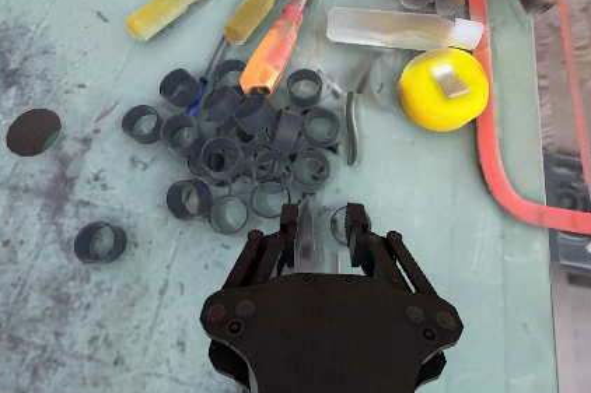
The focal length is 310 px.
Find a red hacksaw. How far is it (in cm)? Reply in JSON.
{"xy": [514, 202], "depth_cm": 23.1}
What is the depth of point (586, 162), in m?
0.246
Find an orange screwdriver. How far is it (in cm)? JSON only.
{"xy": [262, 60], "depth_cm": 23.8}
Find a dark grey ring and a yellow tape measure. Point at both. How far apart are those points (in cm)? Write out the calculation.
Dark grey ring: at (172, 199), depth ≈ 23.2 cm
Yellow tape measure: at (433, 76), depth ≈ 24.1 cm
Offset in the image plane ≈ 22.1 cm
Depth offset = 24.1 - 23.2 = 0.9 cm
Distance = √(offset in the image plane² + depth offset²) = √(22.1² + 0.9²) = 22.1 cm
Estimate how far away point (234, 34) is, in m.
0.272
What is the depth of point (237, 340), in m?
0.099
